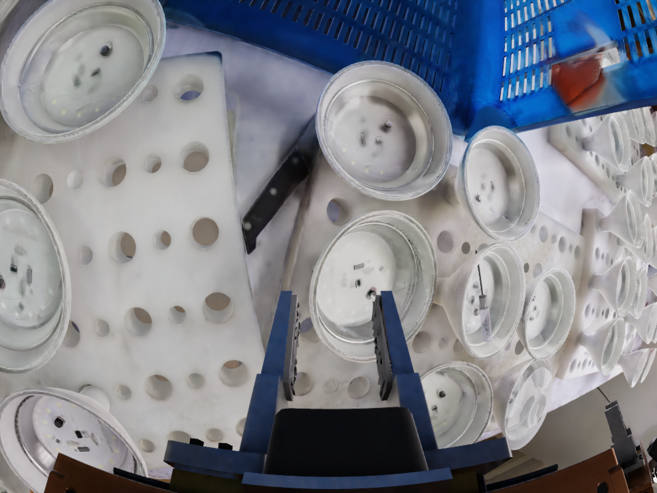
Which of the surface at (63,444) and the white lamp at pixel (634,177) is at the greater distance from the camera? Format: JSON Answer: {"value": "white lamp at pixel (634,177)"}
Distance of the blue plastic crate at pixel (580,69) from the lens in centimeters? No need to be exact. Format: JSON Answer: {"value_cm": 23}
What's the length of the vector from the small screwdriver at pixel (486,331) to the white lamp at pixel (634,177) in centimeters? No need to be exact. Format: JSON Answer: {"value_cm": 61}
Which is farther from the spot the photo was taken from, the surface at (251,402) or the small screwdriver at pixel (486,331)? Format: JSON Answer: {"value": "small screwdriver at pixel (486,331)"}
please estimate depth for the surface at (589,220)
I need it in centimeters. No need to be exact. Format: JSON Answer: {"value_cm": 52}
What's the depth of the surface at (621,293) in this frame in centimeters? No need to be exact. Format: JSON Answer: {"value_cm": 47}
